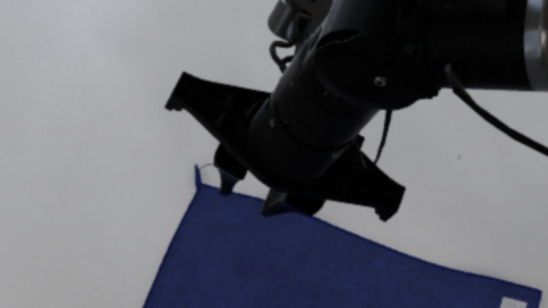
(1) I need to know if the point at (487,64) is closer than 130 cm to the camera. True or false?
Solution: true
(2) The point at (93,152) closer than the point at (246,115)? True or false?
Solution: false
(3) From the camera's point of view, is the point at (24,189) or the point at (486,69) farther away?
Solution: the point at (24,189)
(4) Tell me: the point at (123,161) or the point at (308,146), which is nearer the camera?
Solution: the point at (308,146)
